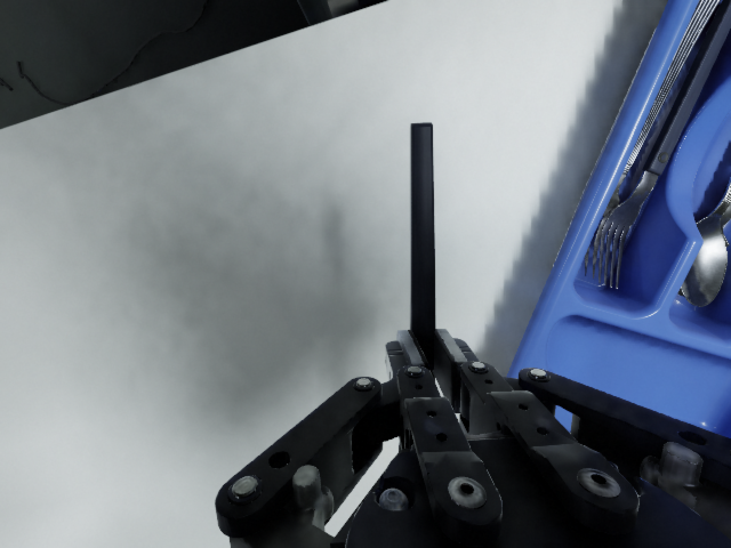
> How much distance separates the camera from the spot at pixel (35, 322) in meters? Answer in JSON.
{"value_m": 0.303}
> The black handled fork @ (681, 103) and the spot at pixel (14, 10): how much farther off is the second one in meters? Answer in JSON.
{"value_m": 0.700}
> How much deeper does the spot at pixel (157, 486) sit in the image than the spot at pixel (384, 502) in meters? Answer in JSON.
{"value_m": 0.269}
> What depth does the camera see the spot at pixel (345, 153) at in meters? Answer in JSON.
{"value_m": 0.255}
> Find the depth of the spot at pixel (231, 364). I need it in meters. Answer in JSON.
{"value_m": 0.302}
